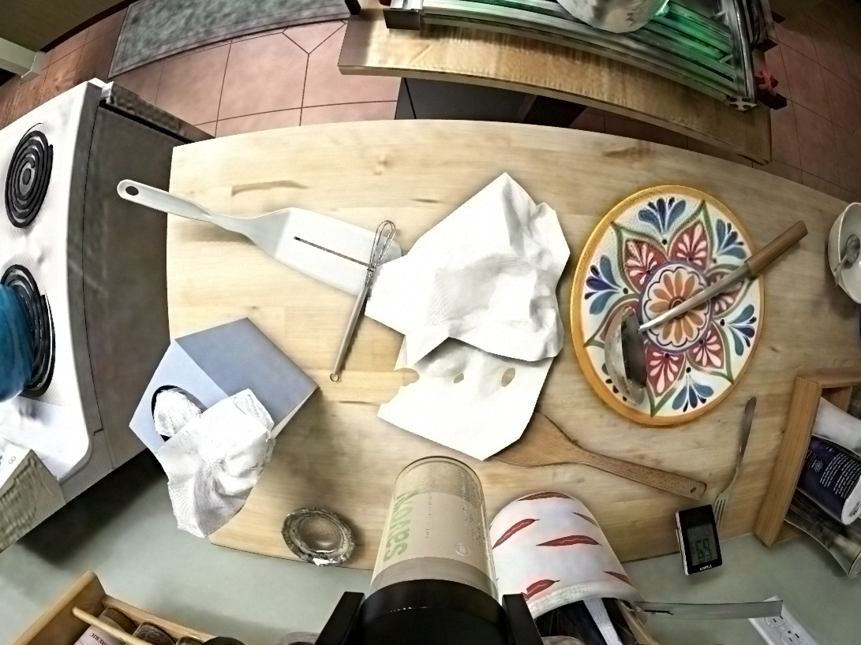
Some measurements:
**Question:** From this vantage point, how far off is the blue tissue box near 233,389? Measure in cm.
**Answer:** ~28.4 cm.

**Question:** Let's figure out how wide the white crumpled sheet near 489,315 is. Measure in cm.
**Answer:** ~19.8 cm.

**Question:** The blue tissue box near 233,389 to the white crumpled sheet near 489,315, how far? Measure in cm.
**Answer:** ~24.2 cm.

**Question:** How far back from the lens is the blue kettle near 1,342? Measure in cm.
**Answer:** ~31.8 cm.

